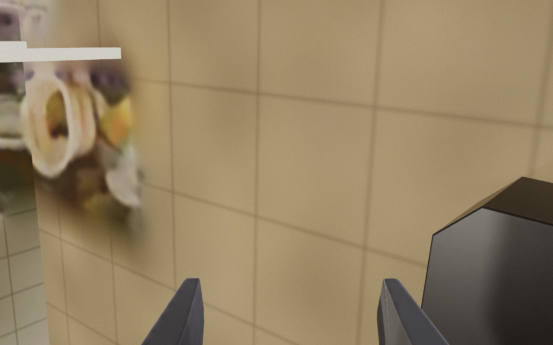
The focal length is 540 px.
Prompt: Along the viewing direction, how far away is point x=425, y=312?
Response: 81.7cm

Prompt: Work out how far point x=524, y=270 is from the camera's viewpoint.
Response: 71.4cm

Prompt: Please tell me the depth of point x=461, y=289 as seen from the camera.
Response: 77.4cm

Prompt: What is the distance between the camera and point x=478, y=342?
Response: 77.3cm

